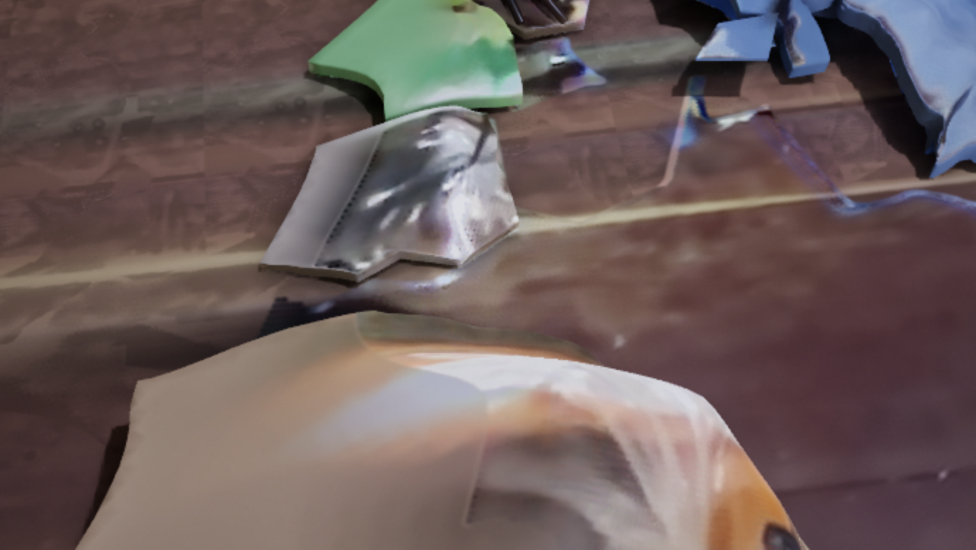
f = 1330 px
Input: Length of the silvery plastic wrap at pixel (356, 182)?
Output: about 4.9 inches
Input: Give the 3D distance separating the green packet at pixel (437, 67) and the silvery plastic wrap at pixel (356, 182).
Output: about 3.3 inches
